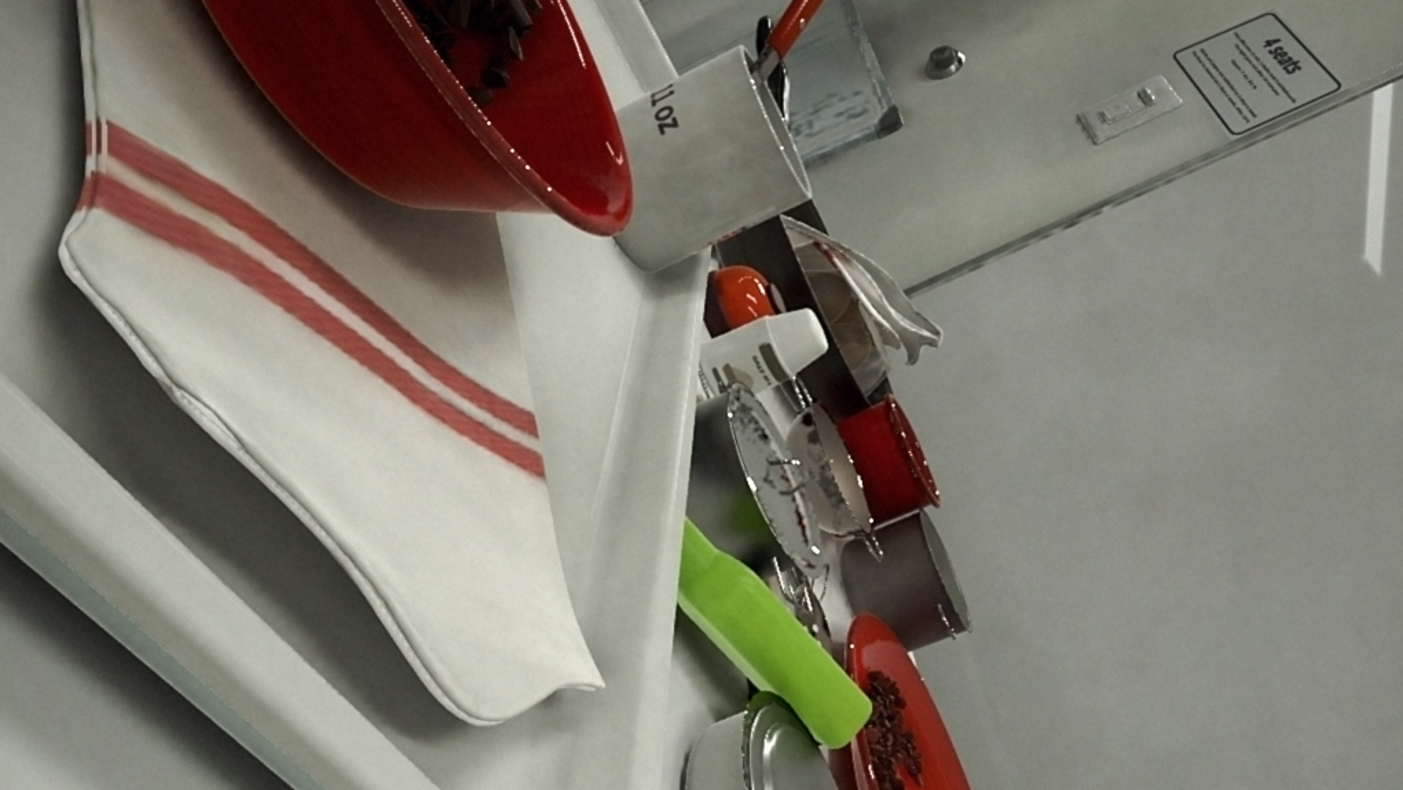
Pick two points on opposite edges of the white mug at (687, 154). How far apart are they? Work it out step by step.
Physical size ≈ 7.7 cm
Endpoints: (656, 89), (726, 237)
Size in pixels = √((726 − 656)² + (237 − 89)²) = 164 px
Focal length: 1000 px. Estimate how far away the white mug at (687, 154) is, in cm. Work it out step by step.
Depth = focal length × physical size / size in pixels = 1000 × 7.7 / 164 = 47.0 cm
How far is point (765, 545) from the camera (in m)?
0.445
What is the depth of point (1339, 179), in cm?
110.4
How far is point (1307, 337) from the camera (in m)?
1.012
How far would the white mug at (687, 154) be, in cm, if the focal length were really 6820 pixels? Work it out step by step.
Depth = focal length × physical size / size in pixels = 6820 × 7.7 / 164 = 320.2 cm
